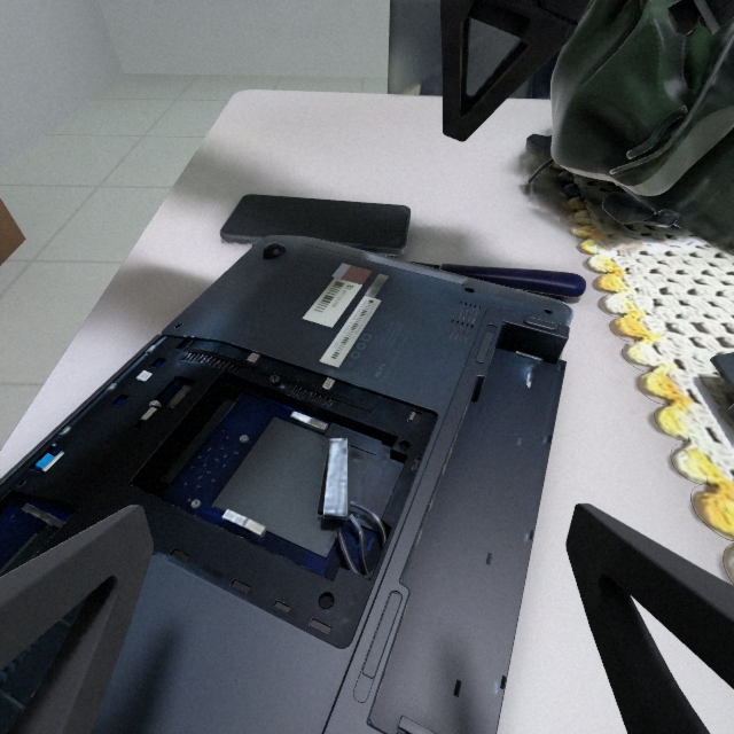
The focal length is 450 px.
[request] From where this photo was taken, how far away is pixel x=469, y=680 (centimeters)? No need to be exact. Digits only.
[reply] 17
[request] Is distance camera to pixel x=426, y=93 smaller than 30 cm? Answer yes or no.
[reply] no
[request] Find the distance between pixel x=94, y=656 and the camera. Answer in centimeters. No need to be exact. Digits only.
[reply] 9
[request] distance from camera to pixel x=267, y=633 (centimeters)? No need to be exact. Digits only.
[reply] 16
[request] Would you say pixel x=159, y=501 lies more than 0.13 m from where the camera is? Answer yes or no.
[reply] yes
